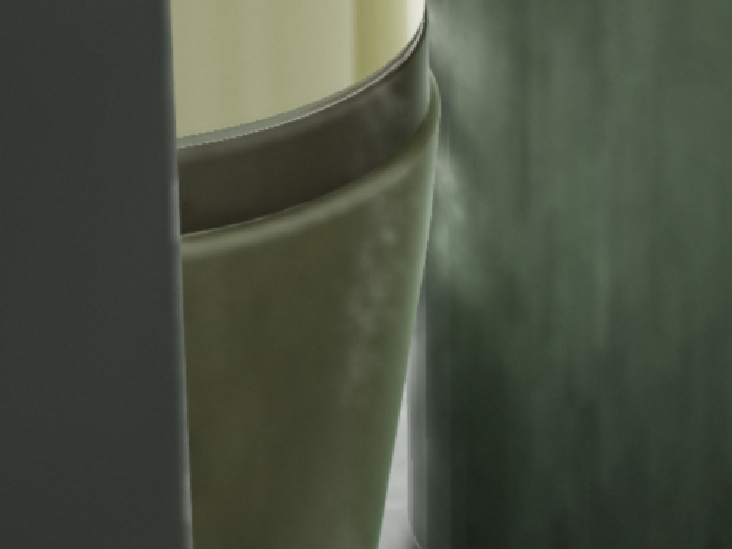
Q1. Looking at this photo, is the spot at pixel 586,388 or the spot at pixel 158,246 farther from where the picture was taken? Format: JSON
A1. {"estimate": "spot at pixel 586,388"}

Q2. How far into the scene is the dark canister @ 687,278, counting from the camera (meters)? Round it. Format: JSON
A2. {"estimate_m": 0.50}

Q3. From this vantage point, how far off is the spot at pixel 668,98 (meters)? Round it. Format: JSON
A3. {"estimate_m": 0.48}

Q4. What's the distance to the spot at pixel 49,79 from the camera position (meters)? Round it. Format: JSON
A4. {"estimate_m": 0.21}

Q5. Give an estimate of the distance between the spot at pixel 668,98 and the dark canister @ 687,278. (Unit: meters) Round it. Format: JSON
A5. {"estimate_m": 0.03}

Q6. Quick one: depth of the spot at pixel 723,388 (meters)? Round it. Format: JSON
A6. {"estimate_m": 0.51}

